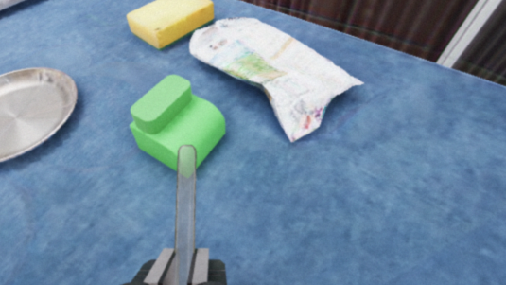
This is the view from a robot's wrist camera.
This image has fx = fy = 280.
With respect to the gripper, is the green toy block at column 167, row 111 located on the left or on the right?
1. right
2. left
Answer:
2. left
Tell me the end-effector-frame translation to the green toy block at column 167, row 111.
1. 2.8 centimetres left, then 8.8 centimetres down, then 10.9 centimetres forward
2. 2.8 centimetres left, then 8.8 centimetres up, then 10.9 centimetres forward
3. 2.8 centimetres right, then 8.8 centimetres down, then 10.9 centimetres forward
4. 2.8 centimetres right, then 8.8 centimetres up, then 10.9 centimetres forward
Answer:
2. 2.8 centimetres left, then 8.8 centimetres up, then 10.9 centimetres forward
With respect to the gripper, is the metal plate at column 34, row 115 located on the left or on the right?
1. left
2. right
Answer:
1. left
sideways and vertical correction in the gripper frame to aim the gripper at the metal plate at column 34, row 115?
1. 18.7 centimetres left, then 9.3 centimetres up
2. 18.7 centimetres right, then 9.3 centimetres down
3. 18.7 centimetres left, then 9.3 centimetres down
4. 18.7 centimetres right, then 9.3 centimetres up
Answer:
1. 18.7 centimetres left, then 9.3 centimetres up
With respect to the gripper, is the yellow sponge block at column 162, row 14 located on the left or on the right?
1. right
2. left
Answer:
2. left
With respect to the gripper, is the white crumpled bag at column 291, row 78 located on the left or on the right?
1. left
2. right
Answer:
2. right
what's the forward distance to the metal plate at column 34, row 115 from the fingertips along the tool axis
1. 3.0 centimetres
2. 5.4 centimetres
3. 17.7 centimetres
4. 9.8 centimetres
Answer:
3. 17.7 centimetres
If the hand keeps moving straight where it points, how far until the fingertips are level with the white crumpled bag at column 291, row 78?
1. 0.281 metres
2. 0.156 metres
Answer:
2. 0.156 metres
